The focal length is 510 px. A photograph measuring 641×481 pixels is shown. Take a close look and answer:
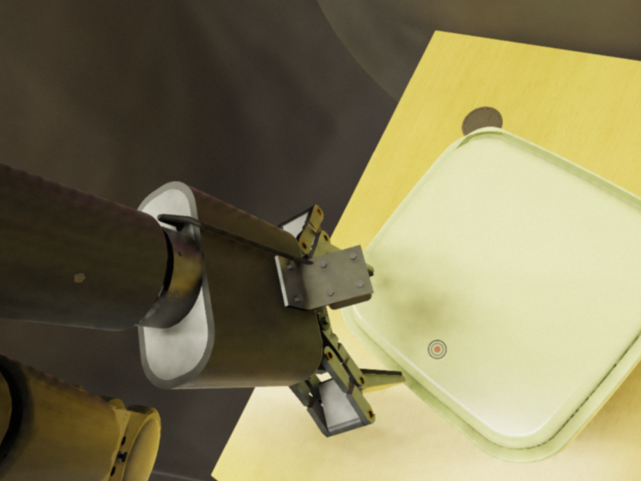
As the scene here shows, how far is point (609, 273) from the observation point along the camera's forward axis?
0.344 m

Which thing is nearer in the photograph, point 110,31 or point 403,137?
point 110,31

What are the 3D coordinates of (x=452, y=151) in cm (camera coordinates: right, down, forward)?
(11.4, -7.6, 43.9)

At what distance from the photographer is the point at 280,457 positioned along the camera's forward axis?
72.1 cm

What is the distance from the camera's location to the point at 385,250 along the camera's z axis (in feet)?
1.403

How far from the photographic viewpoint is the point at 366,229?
2.568ft

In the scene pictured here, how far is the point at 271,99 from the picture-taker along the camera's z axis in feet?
3.422

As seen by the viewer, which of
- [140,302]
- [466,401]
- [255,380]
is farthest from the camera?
[466,401]

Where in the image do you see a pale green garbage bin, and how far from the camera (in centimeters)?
(511, 223), 38.7 centimeters

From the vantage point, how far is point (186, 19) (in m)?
0.843

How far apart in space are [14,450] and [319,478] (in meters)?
0.564

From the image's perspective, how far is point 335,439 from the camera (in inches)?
27.29

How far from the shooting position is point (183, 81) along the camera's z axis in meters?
0.857

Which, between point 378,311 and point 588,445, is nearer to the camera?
point 378,311

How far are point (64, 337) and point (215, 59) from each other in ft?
1.680

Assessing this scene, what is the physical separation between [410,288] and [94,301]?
27.4cm

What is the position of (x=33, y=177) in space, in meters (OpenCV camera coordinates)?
(-0.090, -0.019, 0.168)

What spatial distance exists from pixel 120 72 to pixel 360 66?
0.543 meters
